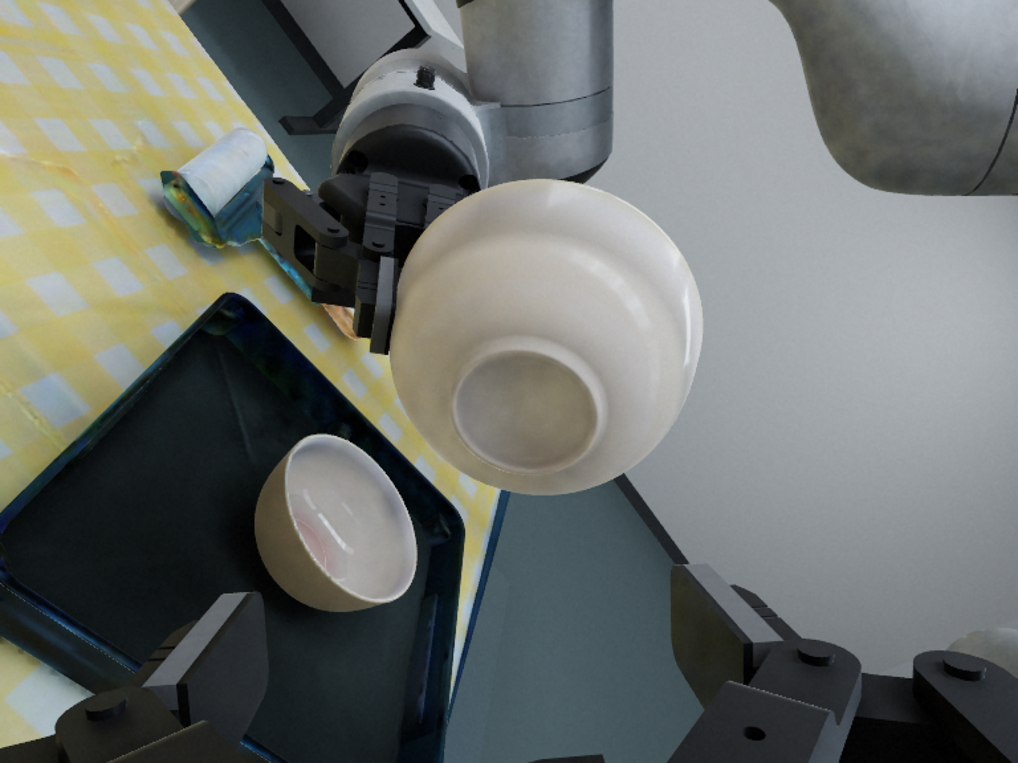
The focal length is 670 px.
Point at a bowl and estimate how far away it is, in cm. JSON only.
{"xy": [571, 353], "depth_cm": 19.7}
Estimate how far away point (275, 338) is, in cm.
50.7
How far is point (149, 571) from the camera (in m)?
0.348
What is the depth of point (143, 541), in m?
0.355
